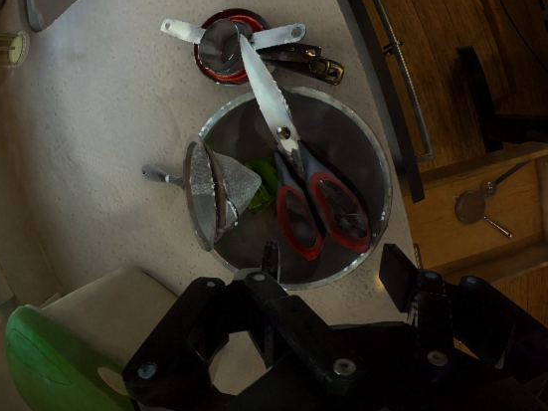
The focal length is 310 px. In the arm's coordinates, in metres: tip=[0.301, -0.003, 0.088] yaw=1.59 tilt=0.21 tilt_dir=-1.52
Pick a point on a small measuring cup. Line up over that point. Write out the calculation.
Small measuring cup: at (225, 43)
Spot straight below the gripper: (335, 195)
Gap right in the image ≈ -0.128 m
Gap up in the image ≈ 0.157 m
Image right, in the arm's axes = (cos(yaw), sin(yaw)) = (cos(1.59), sin(1.59)) = (-0.019, 1.000)
Image up, in the arm's axes = (-sin(yaw), cos(yaw)) = (-1.000, -0.019)
Move = gap right * image right + gap up * image up = -0.128 * (-0.019, 1.000) + 0.157 * (-1.000, -0.019) = (-0.155, -0.131) m
Goal = tip + move = (0.301, -0.003) + (-0.155, -0.131) = (0.146, -0.134) m
Length of the move = sqrt((-0.155)^2 + (-0.131)^2) = 0.203 m
Lined up before the move (within 0.02 m)? 0.203 >= 0.02, so no
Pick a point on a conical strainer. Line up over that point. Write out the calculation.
Conical strainer: at (207, 199)
Spot straight below the gripper: (335, 195)
Gap right in the image ≈ -0.122 m
Gap up in the image ≈ -0.006 m
Image right, in the arm's axes = (cos(yaw), sin(yaw)) = (cos(1.59), sin(1.59)) = (-0.019, 1.000)
Image up, in the arm's axes = (-sin(yaw), cos(yaw)) = (-1.000, -0.019)
Move = gap right * image right + gap up * image up = -0.122 * (-0.019, 1.000) + (-0.006) * (-1.000, -0.019) = (0.008, -0.122) m
Goal = tip + move = (0.301, -0.003) + (0.008, -0.122) = (0.309, -0.125) m
Length of the move = sqrt(0.008^2 + (-0.122)^2) = 0.122 m
Lined up before the move (within 0.02 m)? 0.122 >= 0.02, so no
